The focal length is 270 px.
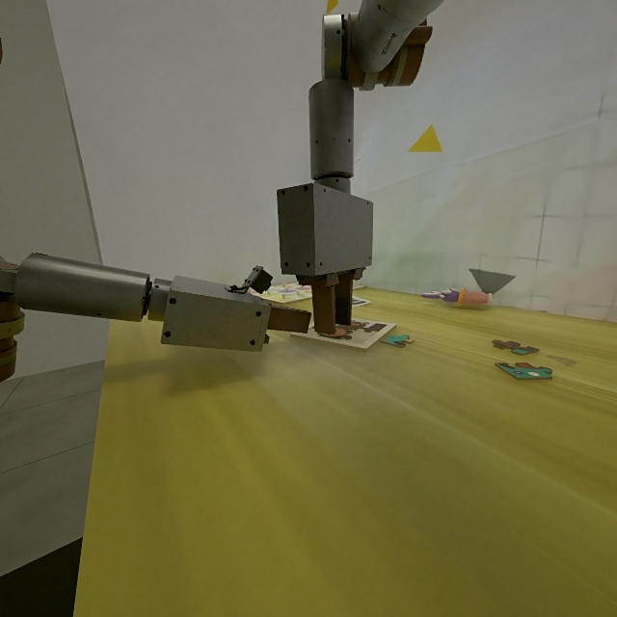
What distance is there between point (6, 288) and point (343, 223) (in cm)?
29.5

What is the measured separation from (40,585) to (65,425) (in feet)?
4.288

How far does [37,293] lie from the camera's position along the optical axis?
209mm

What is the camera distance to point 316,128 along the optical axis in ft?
0.906

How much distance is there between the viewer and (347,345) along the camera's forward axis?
0.305 meters

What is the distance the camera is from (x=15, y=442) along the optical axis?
1.265 meters

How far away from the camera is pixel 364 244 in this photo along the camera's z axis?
342 mm

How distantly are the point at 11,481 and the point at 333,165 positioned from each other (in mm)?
1635

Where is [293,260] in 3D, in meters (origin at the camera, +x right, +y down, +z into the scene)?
(-0.015, -0.047, 0.266)

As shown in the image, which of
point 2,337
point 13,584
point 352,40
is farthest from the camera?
point 13,584

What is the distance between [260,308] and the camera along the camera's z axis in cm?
23.6

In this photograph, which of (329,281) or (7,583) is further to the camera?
(7,583)

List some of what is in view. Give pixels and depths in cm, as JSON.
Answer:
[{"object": "rabbit toy", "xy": [459, 296], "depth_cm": 47.6}, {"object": "pale wooden puzzle board", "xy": [374, 337], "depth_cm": 32.5}]

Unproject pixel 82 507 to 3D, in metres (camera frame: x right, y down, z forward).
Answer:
(-0.784, 0.690, 0.927)

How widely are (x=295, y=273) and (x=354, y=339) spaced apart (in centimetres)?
11.8

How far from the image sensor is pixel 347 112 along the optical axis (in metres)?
0.271

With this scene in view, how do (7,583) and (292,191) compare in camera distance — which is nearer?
(292,191)

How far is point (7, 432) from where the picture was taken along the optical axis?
1336mm
